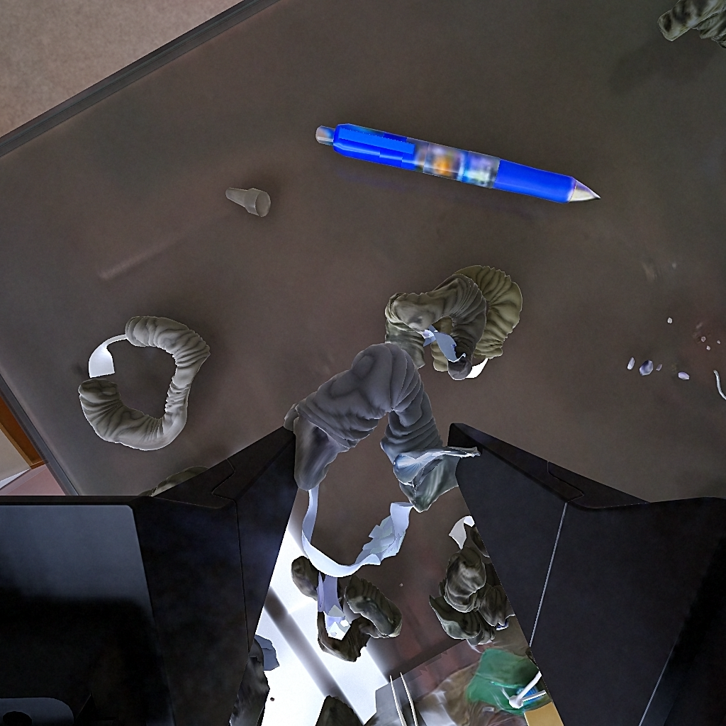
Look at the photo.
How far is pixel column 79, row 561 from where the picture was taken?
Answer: 33 mm
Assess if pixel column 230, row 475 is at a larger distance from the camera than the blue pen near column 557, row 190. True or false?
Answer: false
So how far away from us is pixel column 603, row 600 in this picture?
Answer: 50 mm
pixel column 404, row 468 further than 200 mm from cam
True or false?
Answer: false
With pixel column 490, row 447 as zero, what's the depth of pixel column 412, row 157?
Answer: 77 mm
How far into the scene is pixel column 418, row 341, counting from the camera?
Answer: 166 mm
